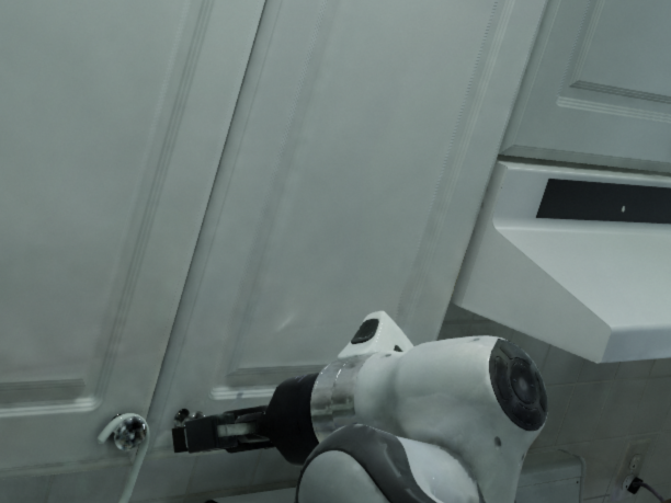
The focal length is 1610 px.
pixel <541, 128> depth estimate	1.65 m
camera range to the white hanger @ <137, 460>	1.38 m
distance from camera to pixel <336, 277>	1.50 m
shallower of pixel <67, 316> and pixel <374, 237>	pixel <67, 316>
nearer item, pixel <667, 318> vs pixel <31, 199>	pixel <31, 199>
